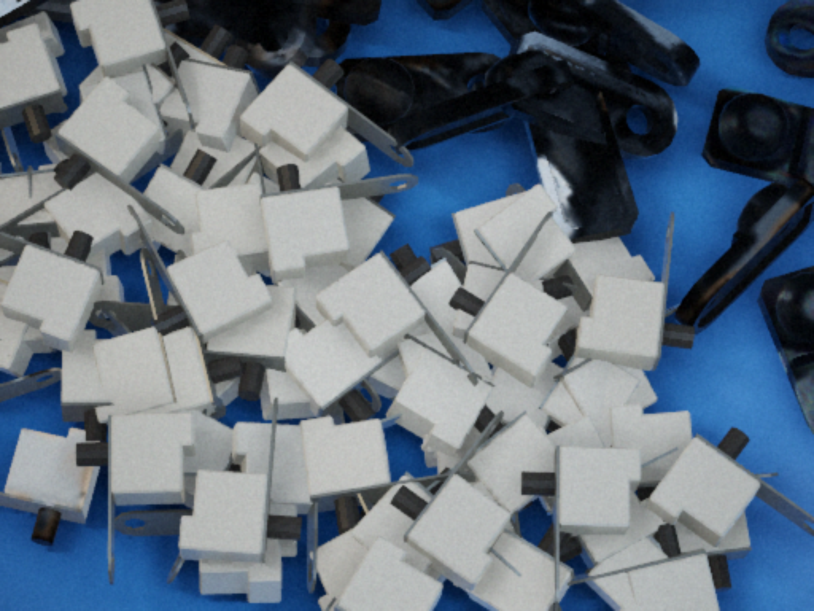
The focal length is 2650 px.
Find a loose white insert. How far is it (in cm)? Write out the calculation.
Location: (51, 497)
Edges: (33, 542), (61, 436)
Size in pixels = sqrt((61 - 33)^2 + (542 - 436)^2) = 110 px
Physical size ≈ 2.4 cm
Distance = focal length * physical size / size in pixels = 2650 * 2.4 / 110 = 57.8 cm
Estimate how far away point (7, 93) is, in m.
0.608
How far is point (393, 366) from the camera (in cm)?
60.0
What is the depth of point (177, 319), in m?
0.594
